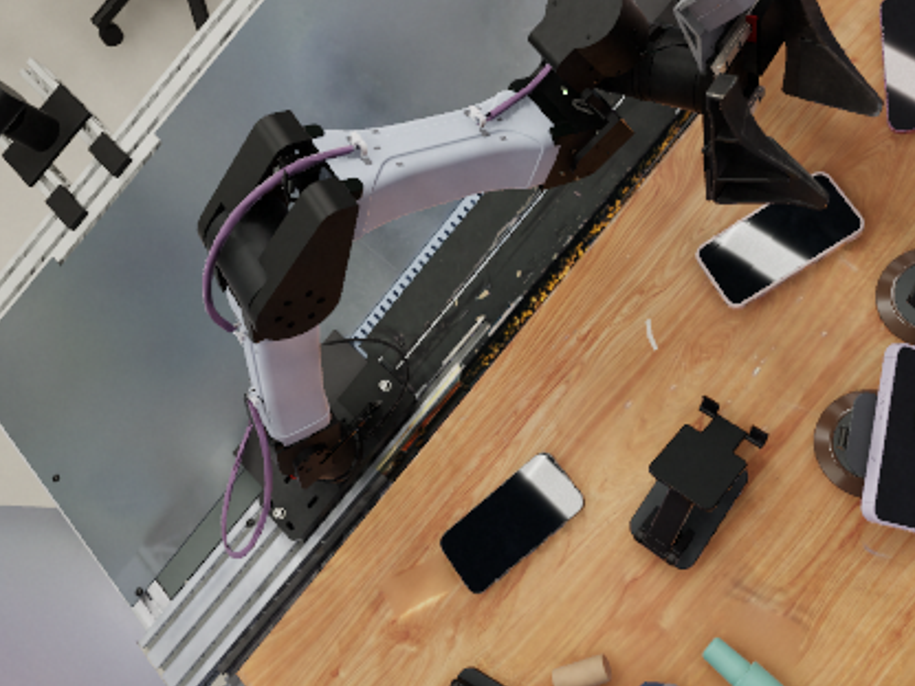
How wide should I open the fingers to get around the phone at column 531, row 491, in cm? 7.0 cm
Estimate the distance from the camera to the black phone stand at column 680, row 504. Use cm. 74.7 cm
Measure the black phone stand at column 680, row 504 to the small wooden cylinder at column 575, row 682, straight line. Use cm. 19.2 cm
